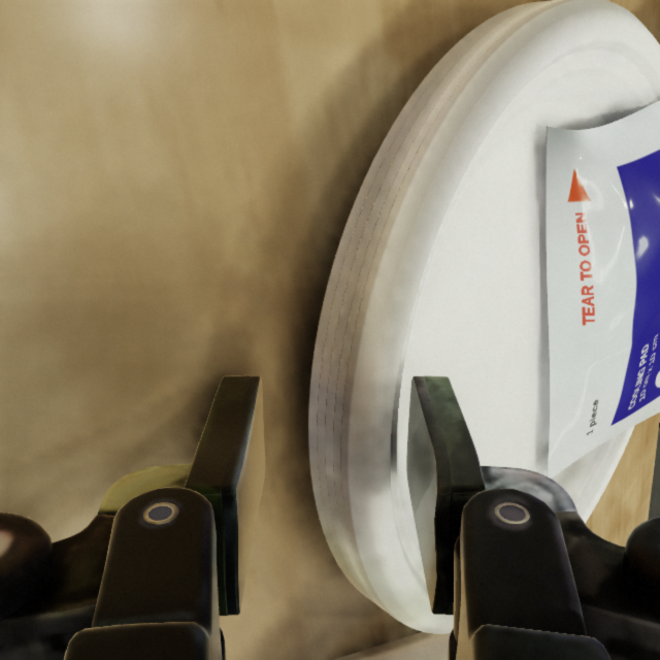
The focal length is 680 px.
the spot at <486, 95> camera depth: 11.7cm
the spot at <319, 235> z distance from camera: 13.5cm
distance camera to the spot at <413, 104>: 12.1cm
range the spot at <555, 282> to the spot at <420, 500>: 8.9cm
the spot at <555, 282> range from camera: 17.8cm
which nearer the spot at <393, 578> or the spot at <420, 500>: The spot at <420, 500>
